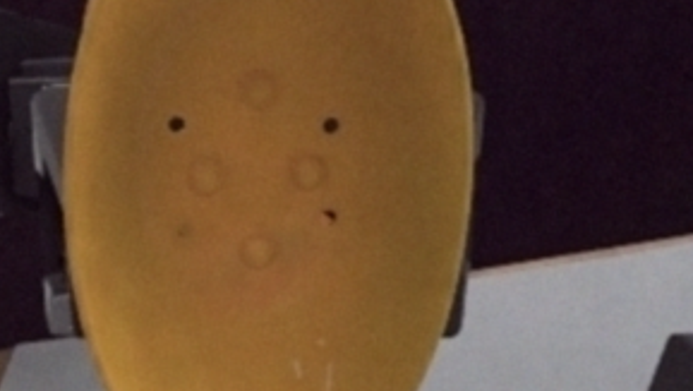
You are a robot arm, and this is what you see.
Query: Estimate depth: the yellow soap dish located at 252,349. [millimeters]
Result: 201 millimeters
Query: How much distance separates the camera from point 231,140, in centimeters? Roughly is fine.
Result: 18 centimeters
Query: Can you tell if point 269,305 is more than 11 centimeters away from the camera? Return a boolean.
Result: true
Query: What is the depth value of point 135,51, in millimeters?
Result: 168 millimeters
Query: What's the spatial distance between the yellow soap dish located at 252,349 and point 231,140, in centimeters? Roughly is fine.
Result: 5 centimeters
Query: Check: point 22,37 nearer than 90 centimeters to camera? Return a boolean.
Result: true
